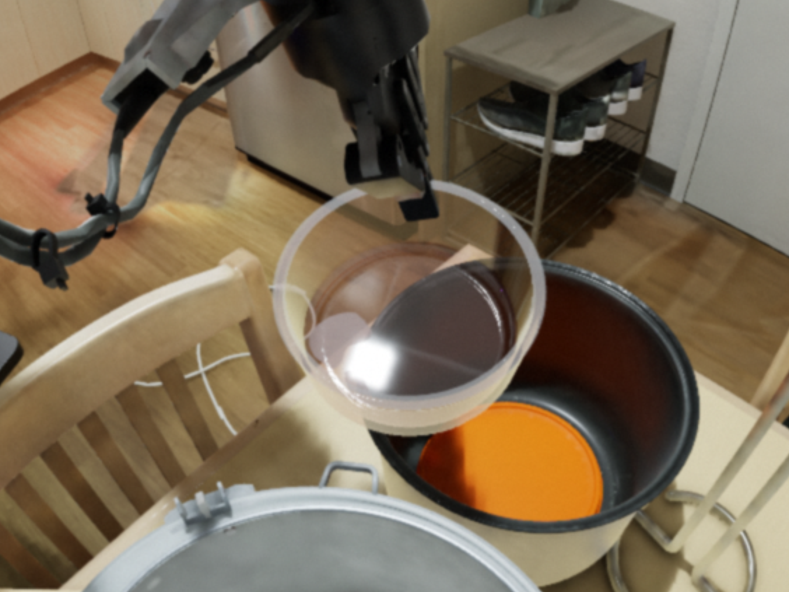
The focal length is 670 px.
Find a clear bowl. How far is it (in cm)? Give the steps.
Pixel: (417, 337)
Edges: (339, 412), (470, 190)
Size in the image = √((470 - 339)² + (412 - 190)²) = 258 px
Physical size ≈ 15.3 cm
Distance from the camera = focal length · physical size / size in the image = 670 · 15.3 / 258 = 39.7 cm
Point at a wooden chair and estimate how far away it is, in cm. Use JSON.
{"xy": [10, 421], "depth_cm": 50.1}
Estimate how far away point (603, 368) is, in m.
0.559
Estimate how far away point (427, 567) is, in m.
0.343
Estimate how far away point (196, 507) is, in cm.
32.1
